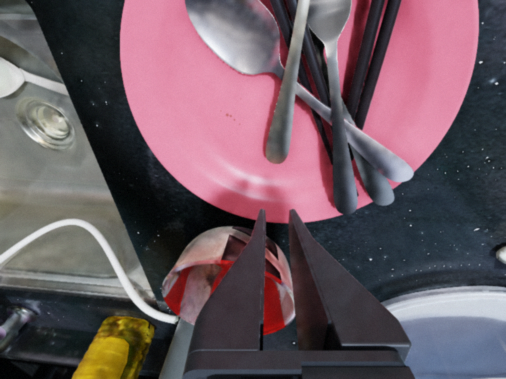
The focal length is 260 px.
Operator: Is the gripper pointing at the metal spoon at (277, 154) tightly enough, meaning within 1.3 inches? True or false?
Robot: True.
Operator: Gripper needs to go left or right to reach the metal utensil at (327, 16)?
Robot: Right.
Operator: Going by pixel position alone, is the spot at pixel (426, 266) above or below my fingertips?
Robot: Below.
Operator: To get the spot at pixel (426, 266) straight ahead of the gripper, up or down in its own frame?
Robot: Down.
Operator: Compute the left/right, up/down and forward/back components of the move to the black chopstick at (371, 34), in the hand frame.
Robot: Right by 2.1 inches; up by 3.6 inches; forward by 1.8 inches.
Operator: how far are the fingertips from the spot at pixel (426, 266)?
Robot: 9.5 inches.
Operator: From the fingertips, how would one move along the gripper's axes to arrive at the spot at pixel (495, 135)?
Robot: Right by 6.6 inches; up by 1.1 inches; forward by 2.8 inches.
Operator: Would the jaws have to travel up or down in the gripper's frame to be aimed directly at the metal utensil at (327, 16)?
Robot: Up.
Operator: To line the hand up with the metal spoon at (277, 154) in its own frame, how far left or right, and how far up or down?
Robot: Right by 0.2 inches; up by 0.6 inches.
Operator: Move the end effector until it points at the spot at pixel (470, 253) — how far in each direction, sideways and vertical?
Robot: Right by 8.3 inches; down by 4.0 inches.
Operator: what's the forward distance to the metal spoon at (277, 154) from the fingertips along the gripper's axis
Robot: 2.7 inches.
